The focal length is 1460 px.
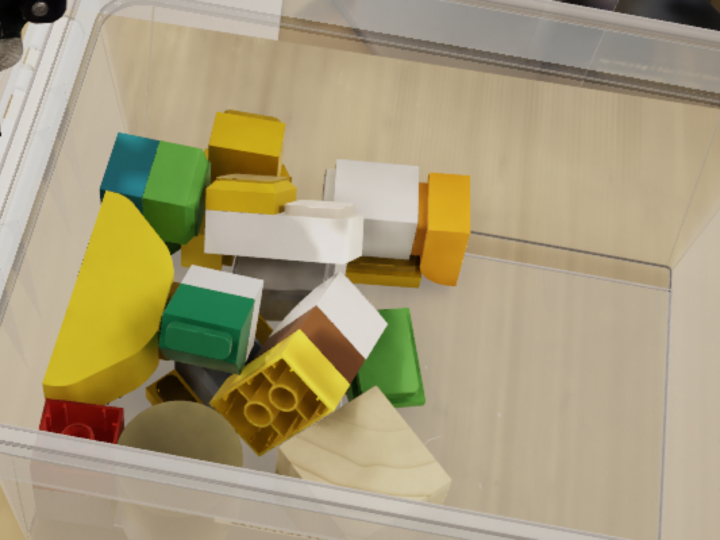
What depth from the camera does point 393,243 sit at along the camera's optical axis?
2.224 ft

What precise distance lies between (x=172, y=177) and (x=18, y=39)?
0.19m

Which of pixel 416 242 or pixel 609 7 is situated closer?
pixel 416 242

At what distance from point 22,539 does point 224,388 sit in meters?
0.11

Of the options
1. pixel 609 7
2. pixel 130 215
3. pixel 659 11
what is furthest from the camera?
pixel 659 11

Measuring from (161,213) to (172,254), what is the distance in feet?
0.18

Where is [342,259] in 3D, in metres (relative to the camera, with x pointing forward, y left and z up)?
(0.628, 0.008, 0.004)

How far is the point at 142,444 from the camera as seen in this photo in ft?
1.92

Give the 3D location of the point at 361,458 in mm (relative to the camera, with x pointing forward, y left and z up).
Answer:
(595, -1, -77)

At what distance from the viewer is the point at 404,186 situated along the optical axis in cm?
67.2

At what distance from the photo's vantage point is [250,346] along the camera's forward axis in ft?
2.05

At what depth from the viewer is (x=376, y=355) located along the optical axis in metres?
0.65

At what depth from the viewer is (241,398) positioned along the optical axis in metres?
0.62

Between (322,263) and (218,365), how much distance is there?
0.280ft

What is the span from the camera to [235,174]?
65.9 centimetres

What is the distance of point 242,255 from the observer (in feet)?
2.10
